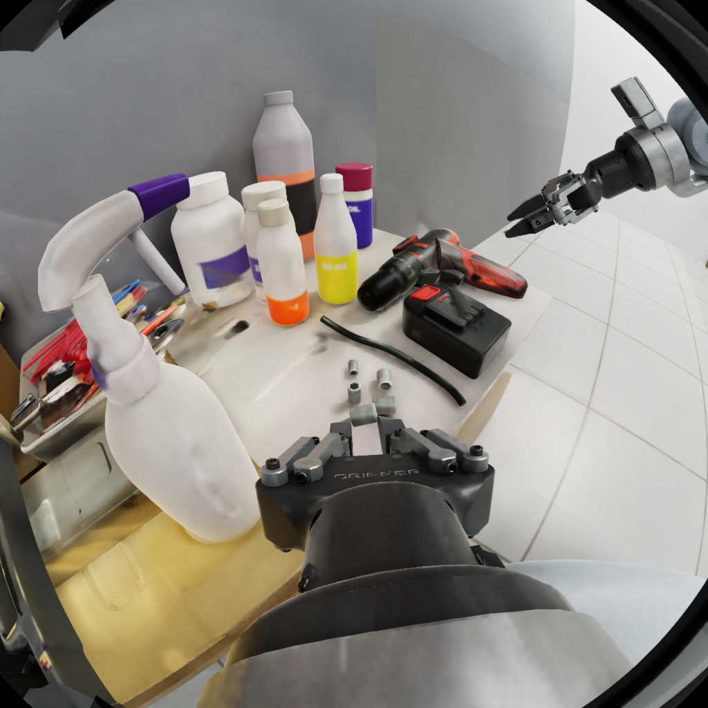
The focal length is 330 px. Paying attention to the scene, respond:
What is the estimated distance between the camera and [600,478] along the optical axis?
49.3cm

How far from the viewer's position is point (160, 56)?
0.754ft

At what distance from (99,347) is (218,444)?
77 mm

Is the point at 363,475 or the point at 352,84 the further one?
the point at 352,84

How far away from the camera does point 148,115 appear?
0.883 feet

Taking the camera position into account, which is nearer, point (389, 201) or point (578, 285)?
point (389, 201)

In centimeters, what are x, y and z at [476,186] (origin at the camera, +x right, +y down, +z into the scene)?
(42.2, -58.0, 98.5)

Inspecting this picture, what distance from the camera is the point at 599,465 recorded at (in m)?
0.513

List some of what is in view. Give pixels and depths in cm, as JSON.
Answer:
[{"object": "black flexible tube", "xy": [421, 366], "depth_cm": 30.9}, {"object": "white plastic bottle", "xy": [171, 434], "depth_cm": 13.1}, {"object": "silver socket", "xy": [362, 417], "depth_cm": 22.2}]

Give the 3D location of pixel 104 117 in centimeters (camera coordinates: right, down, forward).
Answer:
(-28.7, -27.1, 23.0)

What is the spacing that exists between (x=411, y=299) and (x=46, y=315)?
45.1 cm

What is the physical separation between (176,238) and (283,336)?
0.593 feet

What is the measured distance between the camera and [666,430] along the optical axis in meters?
0.542

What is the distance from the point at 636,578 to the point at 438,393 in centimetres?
28.8

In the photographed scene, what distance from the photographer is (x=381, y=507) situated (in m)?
0.075

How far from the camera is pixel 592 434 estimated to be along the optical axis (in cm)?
56.9

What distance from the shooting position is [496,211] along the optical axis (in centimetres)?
123.0

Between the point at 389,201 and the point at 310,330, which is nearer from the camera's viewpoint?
the point at 310,330
